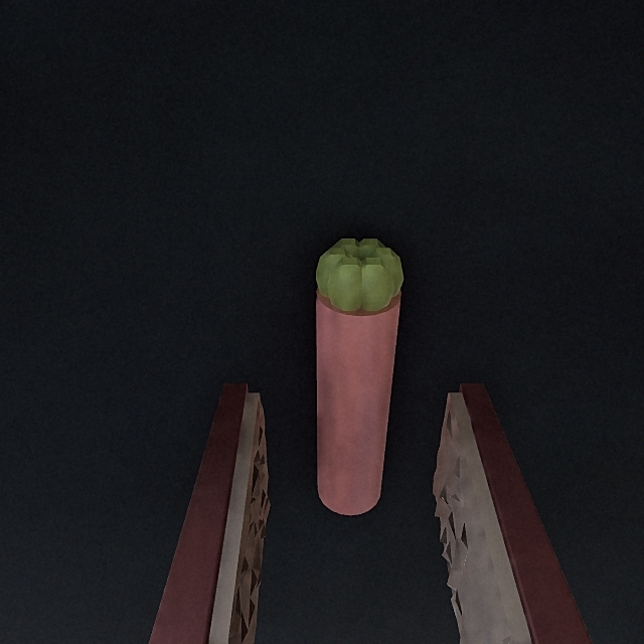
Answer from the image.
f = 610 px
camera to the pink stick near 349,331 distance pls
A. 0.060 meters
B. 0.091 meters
B. 0.091 meters

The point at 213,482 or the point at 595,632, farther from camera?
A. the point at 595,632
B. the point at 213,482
A. the point at 595,632

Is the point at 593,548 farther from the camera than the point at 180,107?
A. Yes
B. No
A. Yes

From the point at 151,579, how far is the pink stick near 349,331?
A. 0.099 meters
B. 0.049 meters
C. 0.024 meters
A. 0.099 meters

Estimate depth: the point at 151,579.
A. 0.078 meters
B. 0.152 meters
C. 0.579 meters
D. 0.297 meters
B. 0.152 meters

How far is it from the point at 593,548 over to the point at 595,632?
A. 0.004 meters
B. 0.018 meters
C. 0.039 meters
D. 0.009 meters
C. 0.039 meters

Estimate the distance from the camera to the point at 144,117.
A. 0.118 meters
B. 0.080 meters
B. 0.080 meters

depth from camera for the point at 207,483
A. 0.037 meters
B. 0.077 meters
B. 0.077 meters

